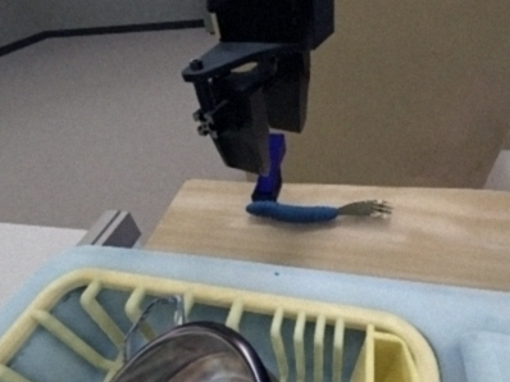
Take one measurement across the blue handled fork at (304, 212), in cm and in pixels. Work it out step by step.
Physical size ~ 13.3 cm
Edges: (247, 212), (391, 212)
Apparent size = 391 - 247 = 144 px
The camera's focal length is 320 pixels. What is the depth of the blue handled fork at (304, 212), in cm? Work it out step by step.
Distance from the camera = focal length * physical size / apparent size = 320 * 13.3 / 144 = 29.6 cm
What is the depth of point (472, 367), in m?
0.114
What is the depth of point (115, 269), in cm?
17.4
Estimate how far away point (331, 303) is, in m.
0.145
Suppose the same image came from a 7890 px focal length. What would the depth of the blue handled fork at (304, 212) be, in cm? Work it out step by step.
Distance from the camera = focal length * physical size / apparent size = 7890 * 13.3 / 144 = 728.7 cm
